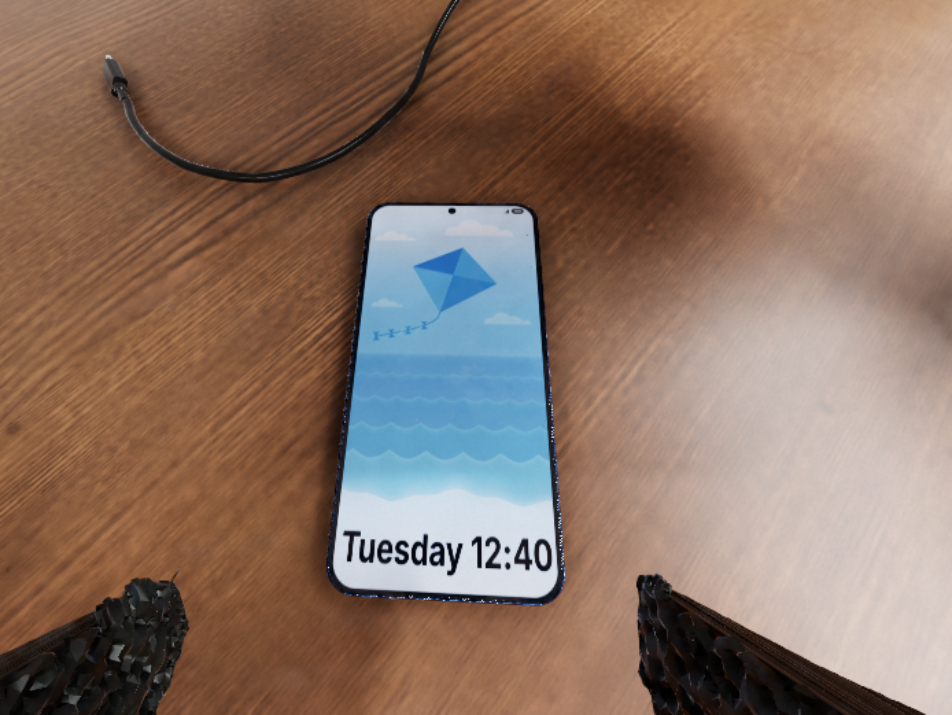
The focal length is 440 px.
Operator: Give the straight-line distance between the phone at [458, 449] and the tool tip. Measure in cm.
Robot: Around 6.8 centimetres to the phone at [458, 449].
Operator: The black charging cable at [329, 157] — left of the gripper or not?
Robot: Yes.
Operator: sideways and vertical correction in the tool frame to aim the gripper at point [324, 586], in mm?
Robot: Shift 29 millimetres left and 37 millimetres down.
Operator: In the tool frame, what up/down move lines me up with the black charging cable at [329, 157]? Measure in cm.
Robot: Move the gripper 11.3 centimetres up.
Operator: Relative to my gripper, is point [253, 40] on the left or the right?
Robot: My answer: left.
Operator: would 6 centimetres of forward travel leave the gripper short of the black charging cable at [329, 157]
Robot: Yes.
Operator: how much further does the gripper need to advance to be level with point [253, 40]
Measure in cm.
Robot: 22.1 centimetres ahead.
